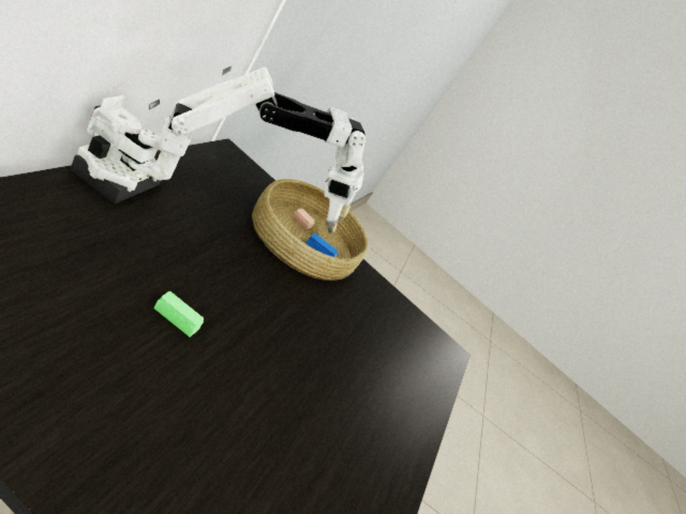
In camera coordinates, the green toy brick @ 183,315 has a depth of 60cm.
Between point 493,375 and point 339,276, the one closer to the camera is point 339,276.
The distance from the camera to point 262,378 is 62cm.
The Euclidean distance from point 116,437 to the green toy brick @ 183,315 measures 16cm.
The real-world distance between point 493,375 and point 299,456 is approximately 206cm.
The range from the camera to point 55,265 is 57cm.
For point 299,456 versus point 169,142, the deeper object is point 169,142.
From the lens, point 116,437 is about 47cm away.
